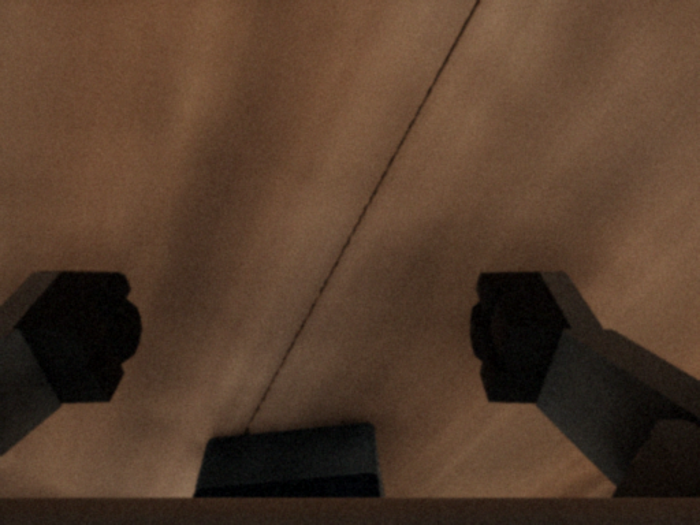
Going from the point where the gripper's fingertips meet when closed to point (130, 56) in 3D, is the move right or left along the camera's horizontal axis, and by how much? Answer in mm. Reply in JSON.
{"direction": "left", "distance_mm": 35}

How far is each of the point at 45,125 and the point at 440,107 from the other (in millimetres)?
85

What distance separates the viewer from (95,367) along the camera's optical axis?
0.077m

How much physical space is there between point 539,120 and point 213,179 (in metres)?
0.074

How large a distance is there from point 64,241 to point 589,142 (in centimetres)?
12.9

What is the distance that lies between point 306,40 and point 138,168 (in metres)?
0.048

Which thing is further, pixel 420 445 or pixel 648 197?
pixel 420 445

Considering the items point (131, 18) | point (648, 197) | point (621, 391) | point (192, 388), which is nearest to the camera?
point (621, 391)

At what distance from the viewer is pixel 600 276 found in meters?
0.125

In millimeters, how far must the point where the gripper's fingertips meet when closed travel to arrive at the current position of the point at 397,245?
37

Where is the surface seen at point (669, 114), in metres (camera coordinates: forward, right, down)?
(0.099, 0.069, -0.032)

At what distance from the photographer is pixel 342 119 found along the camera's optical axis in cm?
10.0

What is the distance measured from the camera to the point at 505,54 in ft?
0.302

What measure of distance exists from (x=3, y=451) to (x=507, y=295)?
0.084m

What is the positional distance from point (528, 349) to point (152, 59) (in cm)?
8.9

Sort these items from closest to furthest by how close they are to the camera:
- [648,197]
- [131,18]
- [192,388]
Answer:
1. [131,18]
2. [648,197]
3. [192,388]

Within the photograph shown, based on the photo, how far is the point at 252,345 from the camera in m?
0.140

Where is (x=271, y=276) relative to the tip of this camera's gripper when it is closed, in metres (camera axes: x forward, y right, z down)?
(0.034, -0.012, -0.002)

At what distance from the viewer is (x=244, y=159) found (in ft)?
0.343

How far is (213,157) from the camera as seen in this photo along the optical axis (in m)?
0.104

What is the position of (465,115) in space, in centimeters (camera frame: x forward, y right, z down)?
(9.9, 2.5, -3.2)

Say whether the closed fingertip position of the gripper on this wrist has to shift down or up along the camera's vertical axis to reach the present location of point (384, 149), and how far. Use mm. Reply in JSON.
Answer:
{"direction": "up", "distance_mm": 32}

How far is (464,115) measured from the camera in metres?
0.099

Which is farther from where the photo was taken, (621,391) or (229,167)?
(229,167)

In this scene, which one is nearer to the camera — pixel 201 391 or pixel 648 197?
pixel 648 197

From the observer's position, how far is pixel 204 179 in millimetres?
108

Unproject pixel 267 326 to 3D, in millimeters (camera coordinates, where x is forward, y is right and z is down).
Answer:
(135, -24, 19)
